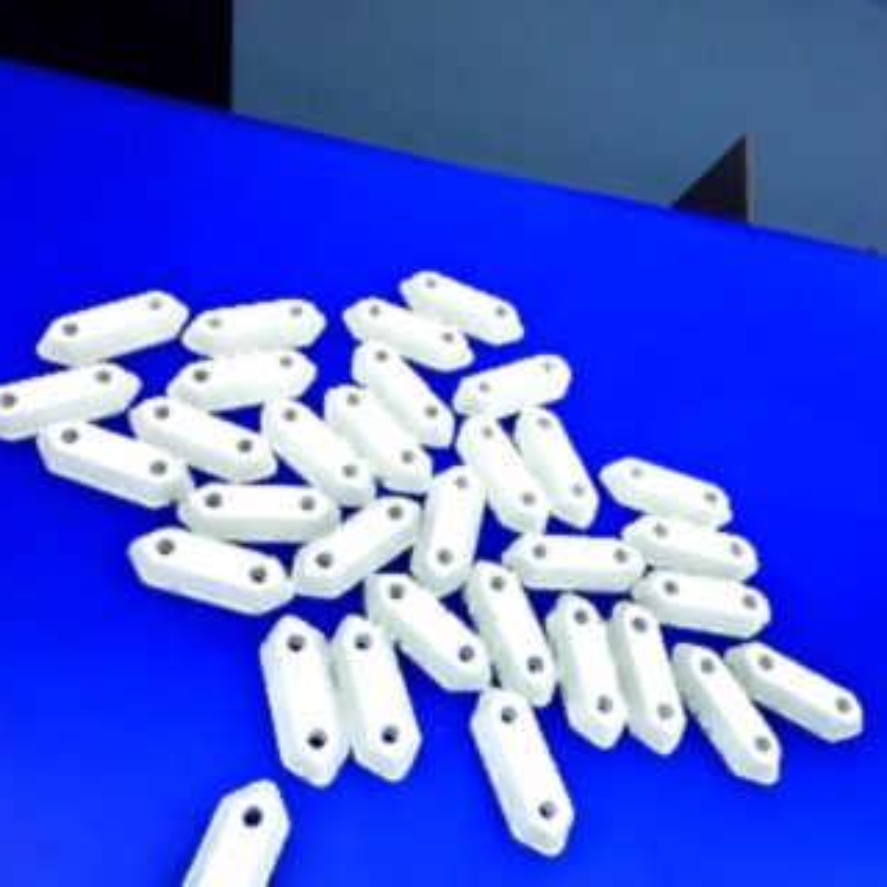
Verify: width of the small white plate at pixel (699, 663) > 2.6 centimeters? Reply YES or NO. NO
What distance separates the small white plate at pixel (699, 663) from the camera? Along the camera's viewing axis, the small white plate at pixel (699, 663) is 20.1 centimeters out.
